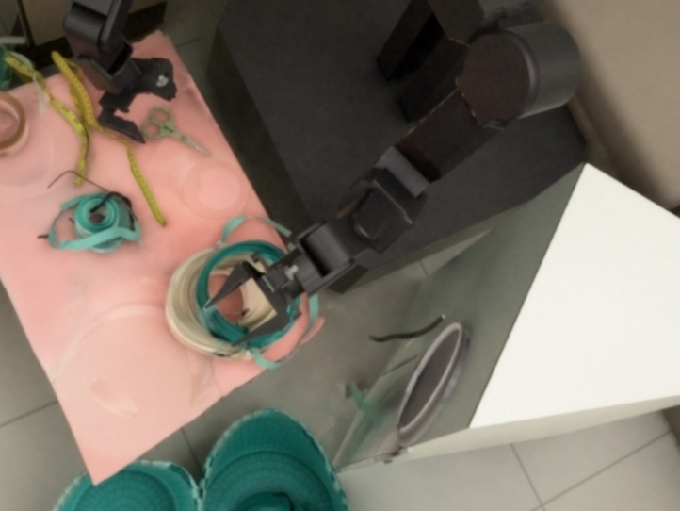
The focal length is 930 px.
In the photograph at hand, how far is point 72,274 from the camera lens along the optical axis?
152.9cm

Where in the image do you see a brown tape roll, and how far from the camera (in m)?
(0, 146), 1.507 m

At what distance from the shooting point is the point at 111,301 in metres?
1.533

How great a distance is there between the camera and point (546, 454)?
6.437 feet

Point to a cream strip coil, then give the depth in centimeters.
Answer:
(184,327), 147.8 centimeters

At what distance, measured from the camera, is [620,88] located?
5.722 feet

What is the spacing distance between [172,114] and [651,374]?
907mm

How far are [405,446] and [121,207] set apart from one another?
1.991ft

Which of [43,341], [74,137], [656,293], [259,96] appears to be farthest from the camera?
[259,96]

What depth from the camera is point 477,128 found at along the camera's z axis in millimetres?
1307

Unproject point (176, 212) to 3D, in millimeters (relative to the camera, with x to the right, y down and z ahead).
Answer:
(-280, -74, 1597)

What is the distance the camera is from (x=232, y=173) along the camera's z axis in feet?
5.378

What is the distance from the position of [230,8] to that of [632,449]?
48.88 inches

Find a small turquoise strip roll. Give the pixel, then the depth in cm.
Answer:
[83,228], 149.2 cm

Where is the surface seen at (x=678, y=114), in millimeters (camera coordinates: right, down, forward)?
(638, -266, 1753)

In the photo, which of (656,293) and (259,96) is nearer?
(656,293)

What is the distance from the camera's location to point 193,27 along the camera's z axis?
79.68 inches

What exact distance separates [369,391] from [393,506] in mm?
229

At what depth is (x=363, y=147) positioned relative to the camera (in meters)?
1.766
